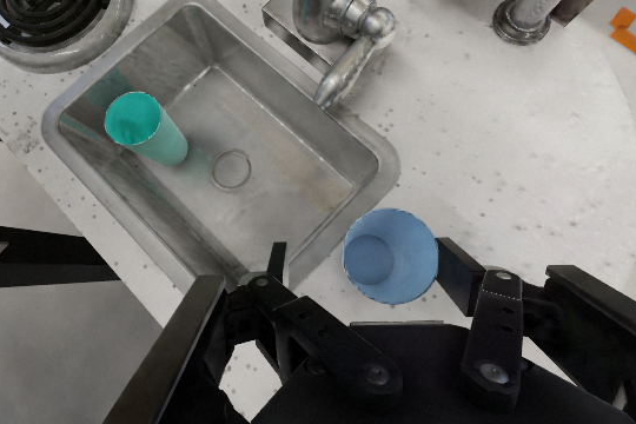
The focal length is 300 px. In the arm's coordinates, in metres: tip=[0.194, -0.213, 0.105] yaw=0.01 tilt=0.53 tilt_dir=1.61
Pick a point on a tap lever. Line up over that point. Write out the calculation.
Tap lever: at (369, 25)
Going straight down, the gripper lands at: (347, 251)
Offset right in the picture ~ 0.018 m
Offset up in the picture ~ 0.142 m
Picture right, in the arm's axes = (cos(yaw), sin(yaw)) = (cos(0.01), sin(0.01)) = (1.000, 0.010)
Picture up, in the arm's axes = (-sin(yaw), cos(yaw)) = (-0.010, 1.000)
Move = offset right * picture right + offset up * picture up = 0.018 * (1.000, 0.010) + 0.142 * (-0.010, 1.000) = (0.017, 0.142) m
Goal = tip + move = (0.194, -0.213) + (0.017, 0.142) = (0.211, -0.071) m
Length of the move = sqrt(0.017**2 + 0.142**2) = 0.143 m
Lined up before the move (within 0.02 m)? 0.143 >= 0.02, so no
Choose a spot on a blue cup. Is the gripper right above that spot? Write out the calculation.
Blue cup: at (397, 276)
Going straight down, the gripper lands at: (347, 251)
Offset right in the picture ~ 0.030 m
Offset up in the picture ~ -0.018 m
Picture right, in the arm's axes = (cos(yaw), sin(yaw)) = (cos(0.01), sin(0.01)) = (1.000, 0.010)
Picture up, in the arm's axes = (-sin(yaw), cos(yaw)) = (-0.010, 1.000)
Move = offset right * picture right + offset up * picture up = 0.030 * (1.000, 0.010) + (-0.018) * (-0.010, 1.000) = (0.030, -0.018) m
Goal = tip + move = (0.194, -0.213) + (0.030, -0.018) = (0.224, -0.231) m
Length of the move = sqrt(0.030**2 + (-0.018)**2) = 0.035 m
Lined up (within 0.02 m)? 0.035 >= 0.02, so no
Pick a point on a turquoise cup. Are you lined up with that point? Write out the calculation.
Turquoise cup: at (145, 121)
Going straight down, the gripper lands at: (347, 251)
Offset right in the picture ~ -0.179 m
Offset up in the picture ~ 0.131 m
Picture right, in the arm's axes = (cos(yaw), sin(yaw)) = (cos(0.01), sin(0.01)) = (1.000, 0.010)
Picture up, in the arm's axes = (-sin(yaw), cos(yaw)) = (-0.010, 1.000)
Move = offset right * picture right + offset up * picture up = -0.179 * (1.000, 0.010) + 0.131 * (-0.010, 1.000) = (-0.180, 0.129) m
Goal = tip + move = (0.194, -0.213) + (-0.180, 0.129) = (0.014, -0.084) m
Length of the move = sqrt((-0.180)**2 + 0.129**2) = 0.221 m
Lined up (within 0.02 m)? 0.221 >= 0.02, so no
